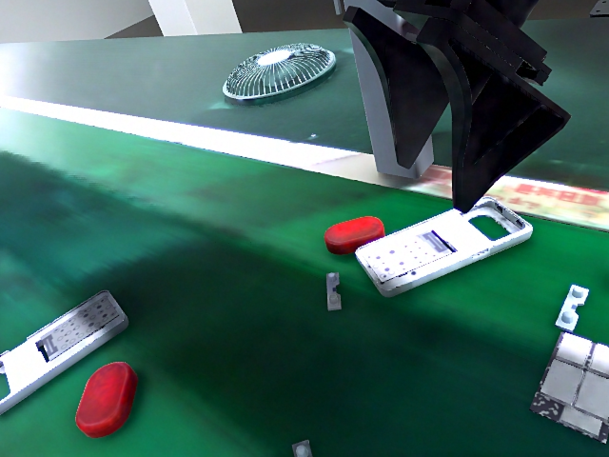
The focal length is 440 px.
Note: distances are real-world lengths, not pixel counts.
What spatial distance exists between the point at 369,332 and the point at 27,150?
2.663 feet

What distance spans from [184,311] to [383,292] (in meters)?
0.18

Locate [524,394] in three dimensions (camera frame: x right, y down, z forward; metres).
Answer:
(0.133, 0.100, 0.268)

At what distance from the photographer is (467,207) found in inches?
11.23

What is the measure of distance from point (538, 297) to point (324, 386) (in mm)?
166

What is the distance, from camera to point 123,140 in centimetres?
77.3

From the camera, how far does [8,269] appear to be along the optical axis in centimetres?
52.3

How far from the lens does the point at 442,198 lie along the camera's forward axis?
1.431ft

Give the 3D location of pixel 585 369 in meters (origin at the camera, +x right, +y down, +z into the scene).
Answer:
(0.170, 0.085, 0.269)

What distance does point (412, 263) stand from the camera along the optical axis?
36.0 cm

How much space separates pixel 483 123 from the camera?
25.3 cm

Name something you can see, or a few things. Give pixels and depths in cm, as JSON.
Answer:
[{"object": "red rounded block", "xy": [106, 388], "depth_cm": 32.8}, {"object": "round fan grille", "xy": [270, 69], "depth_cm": 75.2}, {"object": "small white notched bar", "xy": [571, 303], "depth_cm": 30.7}, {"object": "white rectangular casing", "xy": [454, 228], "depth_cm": 38.2}]

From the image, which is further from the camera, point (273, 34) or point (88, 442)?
point (273, 34)

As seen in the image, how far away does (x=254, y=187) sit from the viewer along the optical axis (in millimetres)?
540

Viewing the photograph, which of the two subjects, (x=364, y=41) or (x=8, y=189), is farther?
(x=8, y=189)

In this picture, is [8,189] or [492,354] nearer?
[492,354]

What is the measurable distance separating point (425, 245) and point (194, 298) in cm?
21.1

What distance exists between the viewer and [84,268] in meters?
0.49
